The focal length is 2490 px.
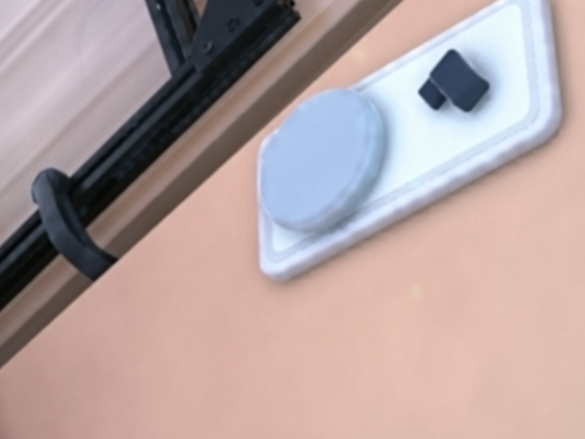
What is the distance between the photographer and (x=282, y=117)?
1245 mm

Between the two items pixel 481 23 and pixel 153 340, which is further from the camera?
pixel 153 340

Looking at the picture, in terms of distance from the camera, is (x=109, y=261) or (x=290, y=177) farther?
(x=109, y=261)

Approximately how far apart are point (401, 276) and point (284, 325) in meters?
0.073

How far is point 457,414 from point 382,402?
48 millimetres

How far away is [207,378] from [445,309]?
0.496 feet

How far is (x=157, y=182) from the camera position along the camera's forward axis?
1.366m

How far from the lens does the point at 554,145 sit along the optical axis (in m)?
1.099

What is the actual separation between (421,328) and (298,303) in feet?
0.285

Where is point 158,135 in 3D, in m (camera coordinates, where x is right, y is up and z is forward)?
(-0.074, 0.046, 1.370)

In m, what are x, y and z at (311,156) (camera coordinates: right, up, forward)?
(0.009, 0.030, 1.178)

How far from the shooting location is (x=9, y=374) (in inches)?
52.02

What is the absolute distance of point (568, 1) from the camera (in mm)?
1131

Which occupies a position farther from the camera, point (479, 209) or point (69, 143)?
point (69, 143)

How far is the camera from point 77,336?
4.241ft

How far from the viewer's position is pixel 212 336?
1.213m

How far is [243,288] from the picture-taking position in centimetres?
121.2

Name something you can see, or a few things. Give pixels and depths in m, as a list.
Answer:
- dark navy rectangular block (464,88): 1.120 m
